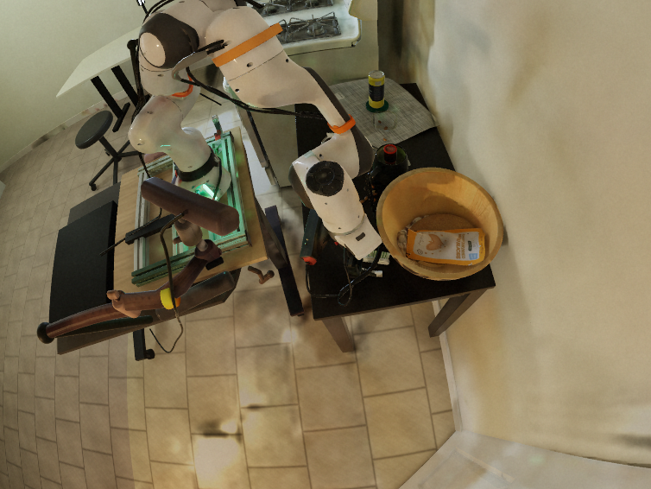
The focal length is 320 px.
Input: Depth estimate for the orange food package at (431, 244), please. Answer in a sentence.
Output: It's about 755 millimeters away.
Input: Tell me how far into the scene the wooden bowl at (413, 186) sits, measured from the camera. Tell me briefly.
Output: Estimated at 825 millimeters.
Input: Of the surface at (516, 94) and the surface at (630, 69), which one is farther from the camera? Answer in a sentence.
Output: The surface at (516, 94) is the farther one.
